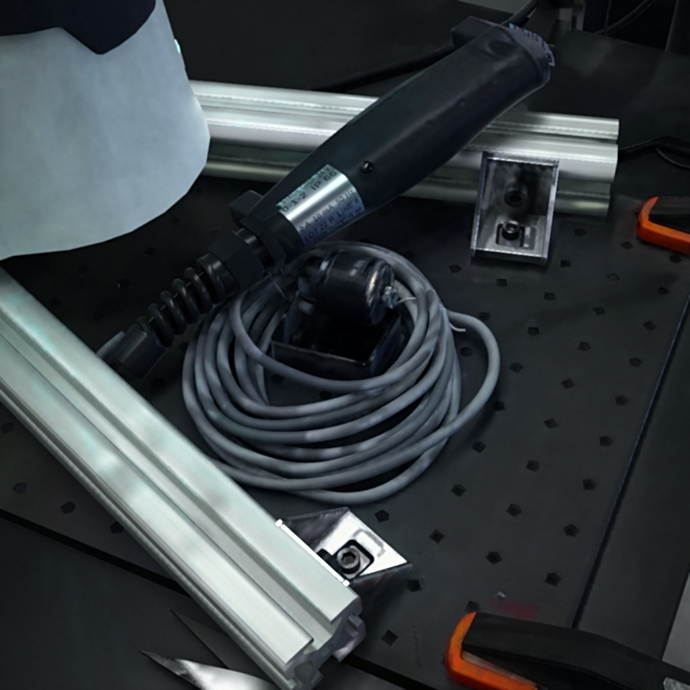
From the camera's viewpoint, the farther of the point at <292, 411> and the point at <427, 253> is the point at <427, 253>.
Between the black cylindrical handle @ <466, 77> and the point at <602, 507>, the nearer to the camera turns out to be the point at <602, 507>.
Looking through the camera, the coiled gray cable @ <215, 371> is about 516 mm away.
The point at <193, 425> is at a depth of 524 mm.
